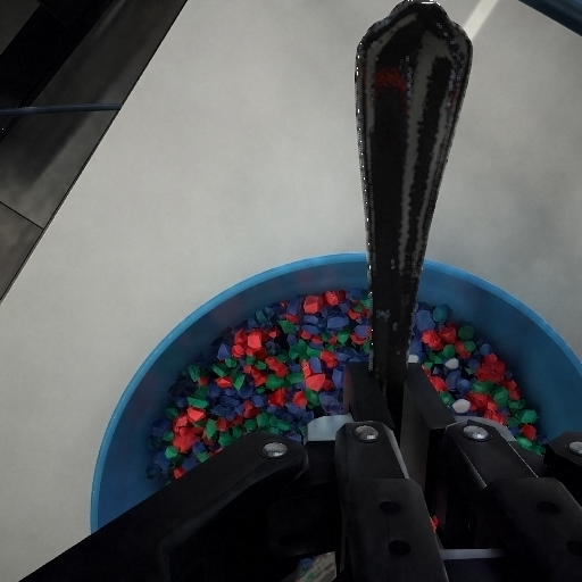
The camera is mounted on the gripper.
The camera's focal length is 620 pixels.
(1) Can you tell how far the metal spoon at x=399, y=139 is from the camera? Report lengths in centimetres. Use a full sentence.
Solution: From where the picture was taken, the metal spoon at x=399, y=139 is about 13.7 cm away.
(2) Of pixel x=235, y=452 and pixel x=343, y=164, is the latter farther from the camera? Yes or no?
Solution: yes
(3) Can you tell if pixel x=525, y=337 is closer to the camera than pixel x=398, y=52? Yes or no?
Solution: no
(4) What's the depth to pixel x=473, y=215? Report lengths in centimetres. Use a full sentence.
Solution: The distance from the camera to pixel x=473, y=215 is 26.2 cm.
(5) Estimate how far from the lens pixel x=338, y=346 is. Report lengths in centimetres. Use a full sentence.
Solution: From the lens, pixel x=338, y=346 is about 23.3 cm away.
(6) What depth would a depth sensor at the camera report for pixel x=578, y=113? Report lengths in centimetres. Use a full sentence.
Solution: From the viewpoint of this photo, pixel x=578, y=113 is 26.0 cm away.
